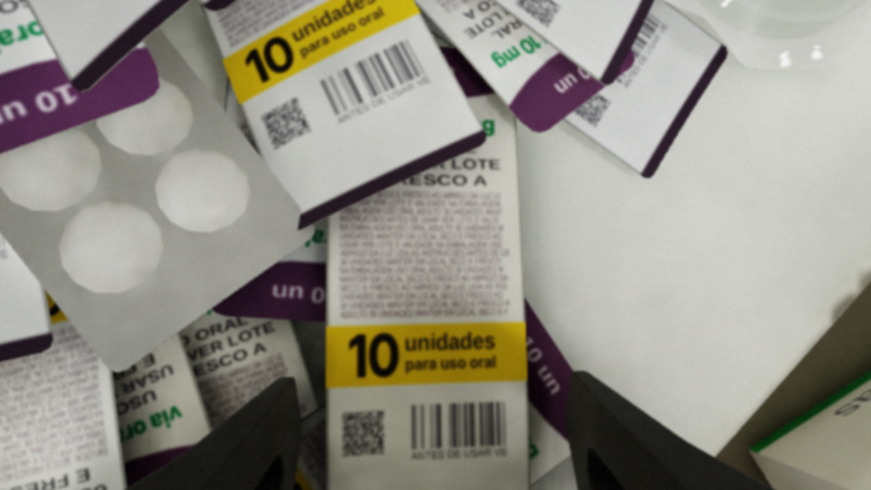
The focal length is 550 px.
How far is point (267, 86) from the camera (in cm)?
11.2
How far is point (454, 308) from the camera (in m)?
0.115
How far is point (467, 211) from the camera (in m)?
0.117
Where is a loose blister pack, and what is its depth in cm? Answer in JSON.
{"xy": [174, 248], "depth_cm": 9.5}
